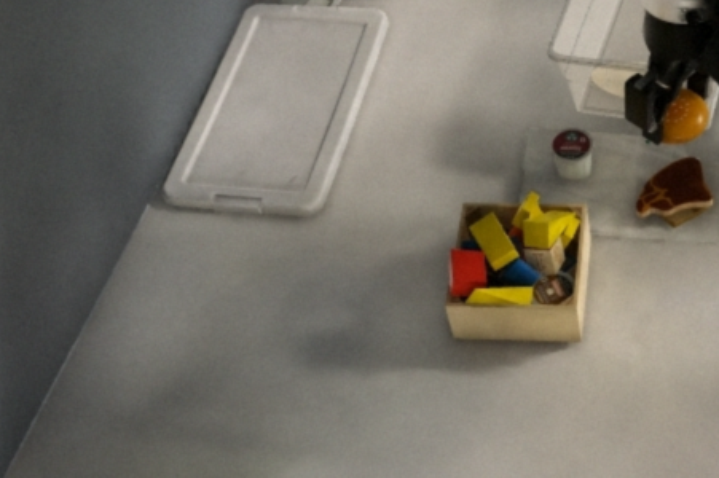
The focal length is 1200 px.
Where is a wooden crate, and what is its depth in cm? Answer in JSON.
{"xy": [487, 322], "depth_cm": 120.4}
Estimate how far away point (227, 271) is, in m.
1.332
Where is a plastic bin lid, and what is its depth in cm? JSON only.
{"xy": [276, 96], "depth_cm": 148.7}
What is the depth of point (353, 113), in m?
1.449
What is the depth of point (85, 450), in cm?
120.9
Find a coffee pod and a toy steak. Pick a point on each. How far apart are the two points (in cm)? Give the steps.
Coffee pod: pixel (577, 155), depth ≈ 130.9 cm
Toy steak: pixel (668, 184), depth ≈ 129.9 cm
Gap across the image ≈ 10.3 cm
Depth gap = 130.9 - 129.9 = 1.0 cm
Straight-line distance = sqrt(gap across the image^2 + depth gap^2) = sqrt(10.3^2 + 1.0^2) = 10.3 cm
